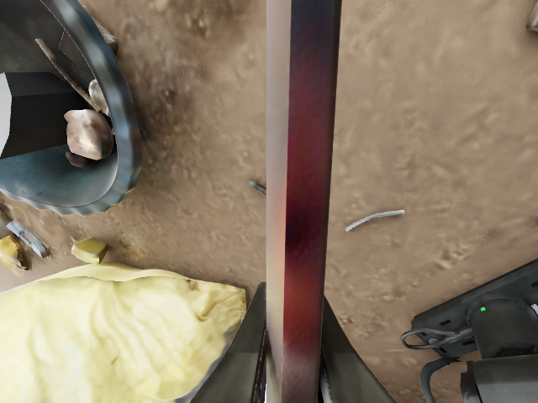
Q: Find: distance between gripper tips and the dark faceted block at pixel <10, 128>. I need it in mm. Tell me briefly.
A: 373 mm away.
